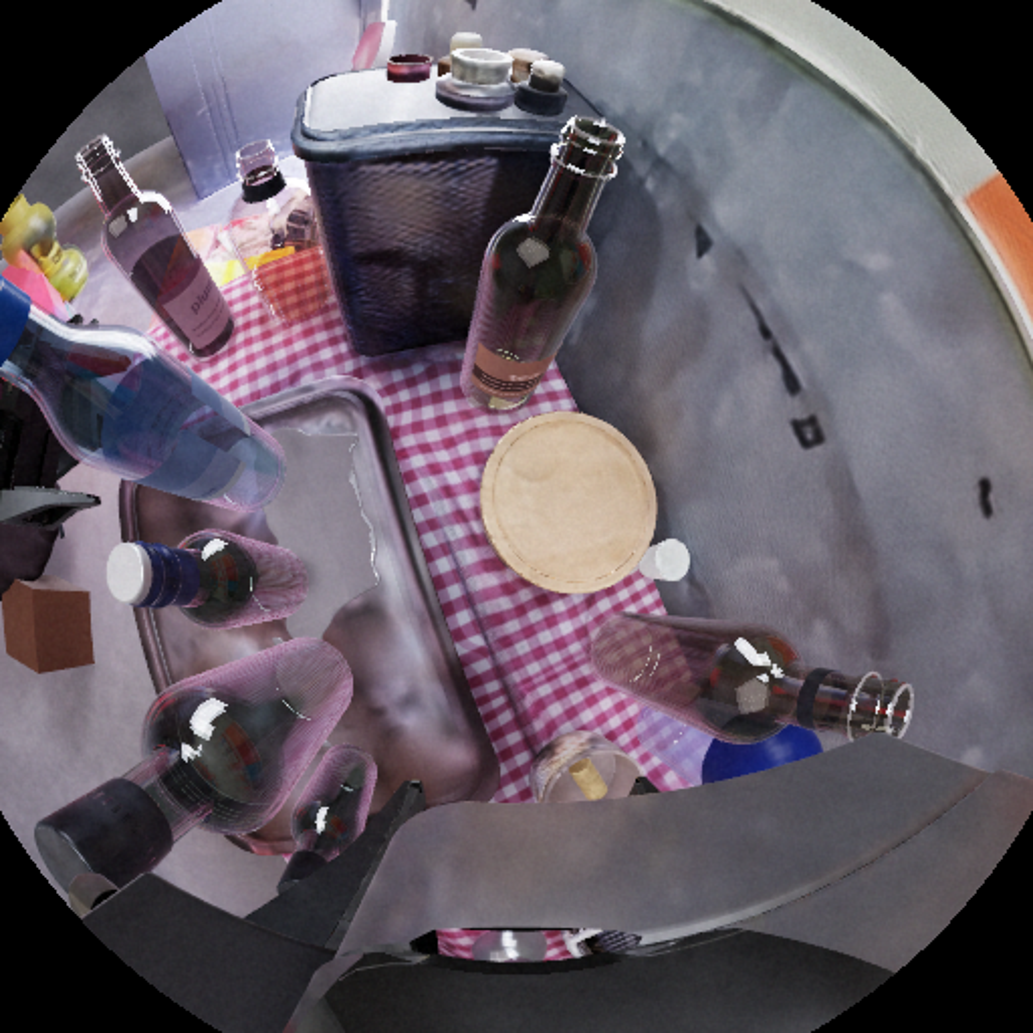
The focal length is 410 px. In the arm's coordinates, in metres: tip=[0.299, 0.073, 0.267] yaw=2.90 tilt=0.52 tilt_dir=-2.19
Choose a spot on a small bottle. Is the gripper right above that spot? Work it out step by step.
Small bottle: at (331, 801)
Spot straight below the gripper: (461, 658)
Error right in the picture ≈ -0.094 m
Error up in the picture ≈ -0.079 m
Picture right, in the arm's axes = (cos(yaw), sin(yaw)) = (cos(2.90), sin(2.90)) = (-0.971, 0.239)
Picture up, in the arm's axes = (-sin(yaw), cos(yaw)) = (-0.239, -0.971)
Move = error right · picture right + error up · picture up = -0.094 · (-0.971, 0.239) + (-0.079) · (-0.239, -0.971) = (0.110, 0.054) m
New position = tip + move = (0.299, 0.073) + (0.110, 0.054) = (0.409, 0.127) m
Length of the move = √(0.110² + 0.054²) = 0.123 m
Lined up (within 0.02 m)? 0.123 ≥ 0.02, so no
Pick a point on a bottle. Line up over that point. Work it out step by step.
Bottle: at (535, 251)
Spot straight below the gripper: (461, 658)
Error right in the picture ≈ 0.019 m
Error up in the picture ≈ 0.241 m
Picture right, in the arm's axes = (cos(yaw), sin(yaw)) = (cos(2.90), sin(2.90)) = (-0.971, 0.239)
Picture up, in the arm's axes = (-sin(yaw), cos(yaw)) = (-0.239, -0.971)
Move = error right · picture right + error up · picture up = 0.019 · (-0.971, 0.239) + 0.241 · (-0.239, -0.971) = (-0.076, -0.229) m
New position = tip + move = (0.299, 0.073) + (-0.076, -0.229) = (0.223, -0.156) m
Length of the move = √((-0.076)² + (-0.229)²) = 0.241 m
Lined up before moving (within 0.02 m)? 0.241 ≥ 0.02, so no
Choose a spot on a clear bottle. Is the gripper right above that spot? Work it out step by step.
Clear bottle: at (184, 440)
Spot straight below the gripper: (461, 658)
Error right in the picture ≈ -0.166 m
Error up in the picture ≈ 0.132 m
Picture right, in the arm's axes = (cos(yaw), sin(yaw)) = (cos(2.90), sin(2.90)) = (-0.971, 0.239)
Picture up, in the arm's axes = (-sin(yaw), cos(yaw)) = (-0.239, -0.971)
Move = error right · picture right + error up · picture up = -0.166 · (-0.971, 0.239) + 0.132 · (-0.239, -0.971) = (0.130, -0.168) m
New position = tip + move = (0.299, 0.073) + (0.130, -0.168) = (0.429, -0.095) m
Length of the move = √(0.130² + (-0.168)²) = 0.212 m
Lined up (within 0.02 m)? 0.212 ≥ 0.02, so no
